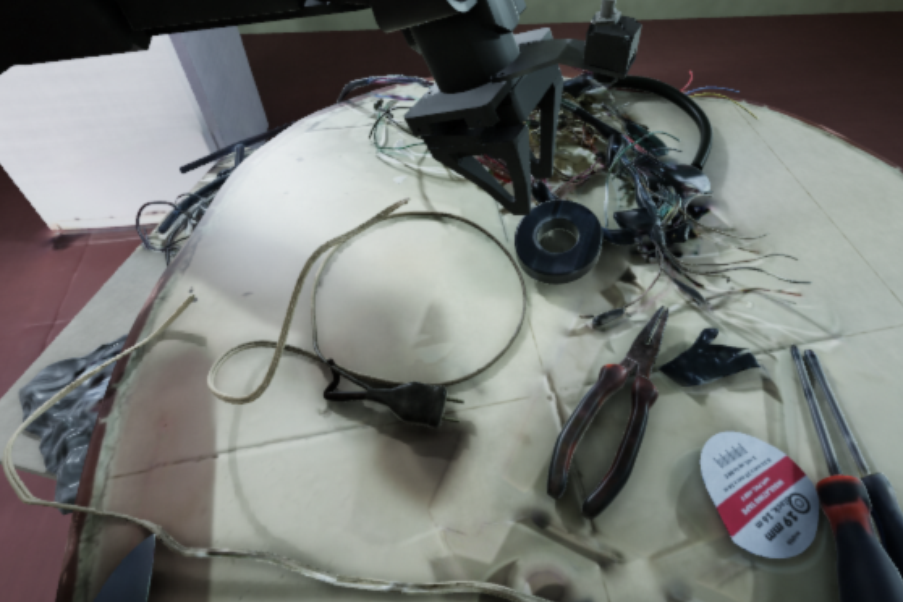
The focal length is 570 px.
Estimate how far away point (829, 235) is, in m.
0.51
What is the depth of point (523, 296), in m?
0.45
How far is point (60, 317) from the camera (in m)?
1.73
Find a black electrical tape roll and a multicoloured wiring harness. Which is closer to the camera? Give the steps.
Black electrical tape roll: pixel (536, 256), depth: about 45.6 cm
Multicoloured wiring harness: pixel (683, 186), depth: about 52.1 cm
Compare the depths: 45.6 < 52.1
Answer: black electrical tape roll
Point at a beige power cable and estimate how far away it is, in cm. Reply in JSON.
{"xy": [279, 351], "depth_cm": 33.2}
